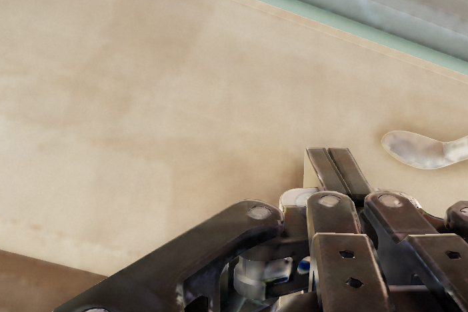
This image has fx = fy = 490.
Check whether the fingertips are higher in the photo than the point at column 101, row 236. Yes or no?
Yes.

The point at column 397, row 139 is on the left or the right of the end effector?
Right, that's it.

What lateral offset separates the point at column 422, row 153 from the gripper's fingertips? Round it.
Something like 4 centimeters right.

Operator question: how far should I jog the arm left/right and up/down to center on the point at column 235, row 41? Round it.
Go 3 centimeters left and 4 centimeters up.

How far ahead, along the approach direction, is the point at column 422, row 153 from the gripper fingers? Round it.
Around 2 centimeters to go.

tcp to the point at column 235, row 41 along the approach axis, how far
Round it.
Looks like 5 centimeters.

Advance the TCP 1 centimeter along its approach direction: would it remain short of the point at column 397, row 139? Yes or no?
yes

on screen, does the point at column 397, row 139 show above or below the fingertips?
The point at column 397, row 139 appears above the fingertips in the picture.

